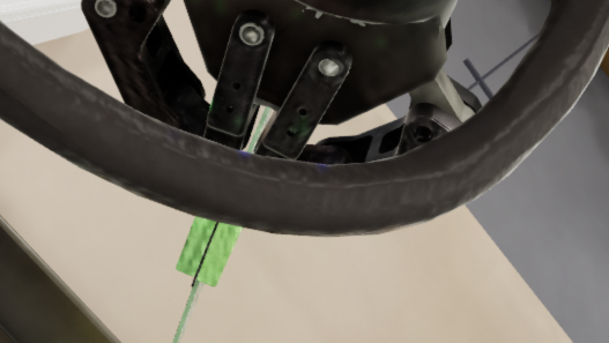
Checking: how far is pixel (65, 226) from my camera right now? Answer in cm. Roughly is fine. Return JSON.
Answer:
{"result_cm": 88}
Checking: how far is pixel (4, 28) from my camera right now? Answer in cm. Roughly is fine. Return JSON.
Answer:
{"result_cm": 43}
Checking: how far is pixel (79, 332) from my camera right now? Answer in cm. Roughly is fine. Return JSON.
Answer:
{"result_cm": 82}
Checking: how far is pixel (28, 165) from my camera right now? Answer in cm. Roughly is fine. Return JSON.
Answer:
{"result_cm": 88}
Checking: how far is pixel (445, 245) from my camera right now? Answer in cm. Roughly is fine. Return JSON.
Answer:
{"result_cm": 108}
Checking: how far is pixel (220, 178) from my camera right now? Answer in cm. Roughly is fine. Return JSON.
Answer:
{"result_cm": 45}
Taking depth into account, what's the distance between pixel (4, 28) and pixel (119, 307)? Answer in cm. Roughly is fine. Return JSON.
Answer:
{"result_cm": 46}
